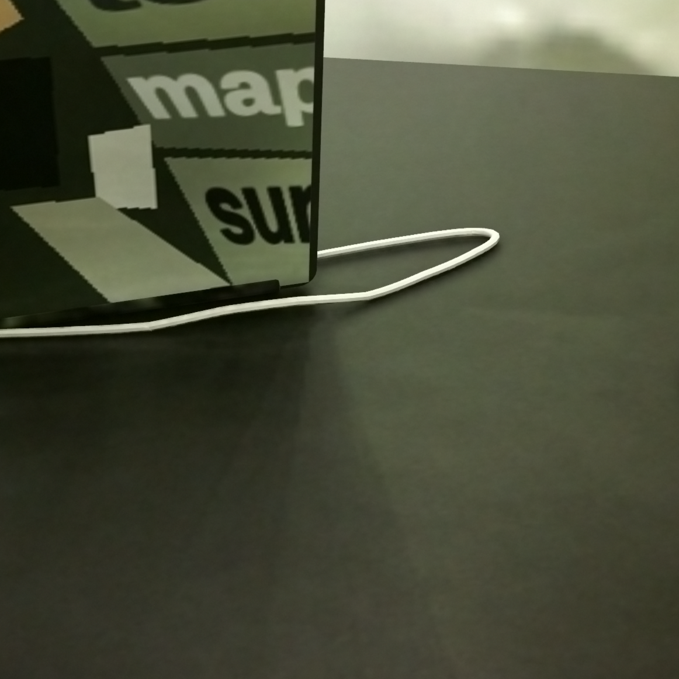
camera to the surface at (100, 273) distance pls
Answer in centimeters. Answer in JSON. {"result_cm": 79.0}
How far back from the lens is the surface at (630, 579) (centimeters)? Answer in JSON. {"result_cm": 59.6}
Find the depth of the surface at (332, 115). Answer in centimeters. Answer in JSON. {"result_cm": 105.5}
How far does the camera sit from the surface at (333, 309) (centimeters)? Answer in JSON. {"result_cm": 80.4}
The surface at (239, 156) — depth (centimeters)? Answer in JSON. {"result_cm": 76.1}
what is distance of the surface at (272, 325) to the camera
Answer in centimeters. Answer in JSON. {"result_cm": 79.3}
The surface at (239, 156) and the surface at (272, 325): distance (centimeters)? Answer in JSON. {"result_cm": 8.5}
